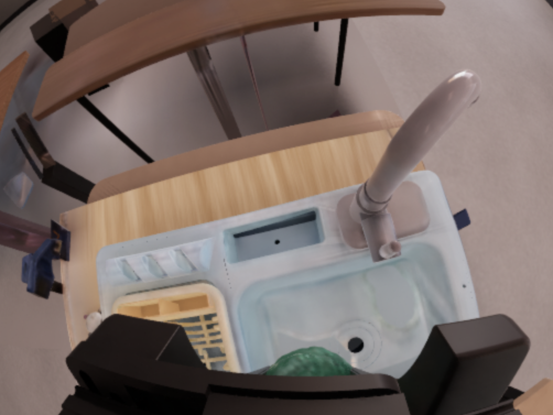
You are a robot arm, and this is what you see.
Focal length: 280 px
- Looking at this photo, what's the depth of the grey faucet spout at pixel x=448, y=100?
- 10.6 cm
- Estimate, in the real 3D scene, the distance from the yellow dish rack at pixel x=197, y=301 to the grey faucet spout at pixel x=448, y=100.
- 28.8 cm
- What's the range from the camera to the yellow dish rack at pixel x=197, y=301?
- 28.7 cm
- Which object lies further away from the lens, the surface at x=245, y=313 or the blue clamp at pixel x=40, y=268?
- the blue clamp at pixel x=40, y=268
- Estimate the true distance between the surface at x=58, y=244 and the blue clamp at pixel x=40, y=268.
- 5.3 cm
- The surface at x=380, y=279 vs the surface at x=378, y=252: how much deeper into the scene is the first?
- 9.2 cm
- So how far is the surface at x=437, y=138 from the surface at x=378, y=252?
- 10.9 cm
